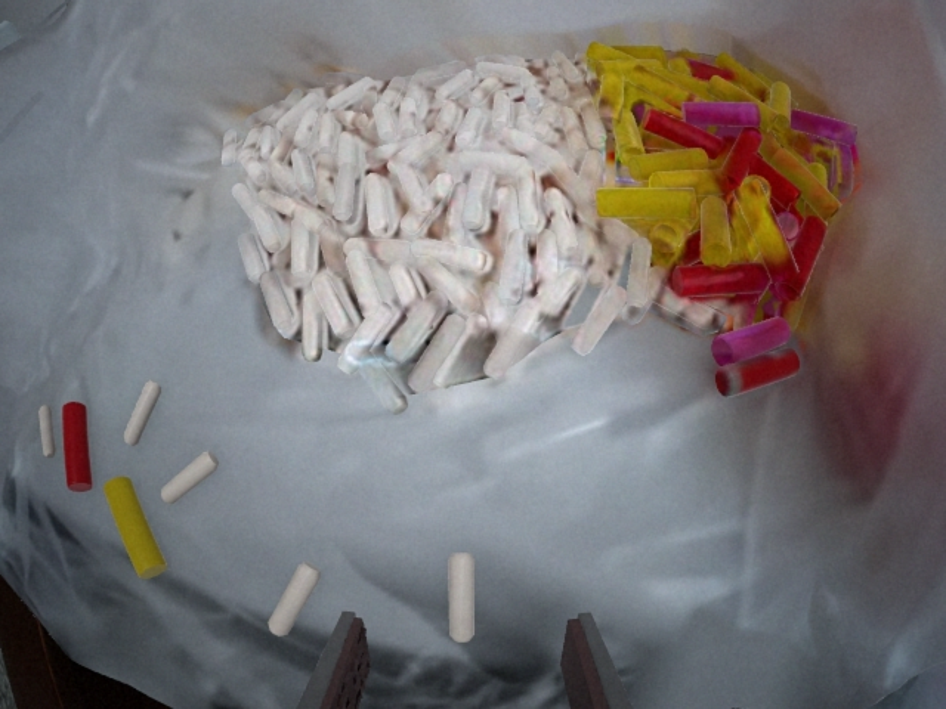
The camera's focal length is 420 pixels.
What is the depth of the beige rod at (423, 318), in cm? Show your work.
Physical size ≈ 3.2 cm
Edge pixels: (390, 360), (443, 294)
Size in pixels = √((443 - 390)² + (360 - 294)²) = 85 px
Depth = focal length · physical size / size in pixels = 420 · 3.2 / 85 = 15.8 cm
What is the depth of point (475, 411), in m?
0.158
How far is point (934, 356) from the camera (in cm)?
9.5
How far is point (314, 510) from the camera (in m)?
0.142
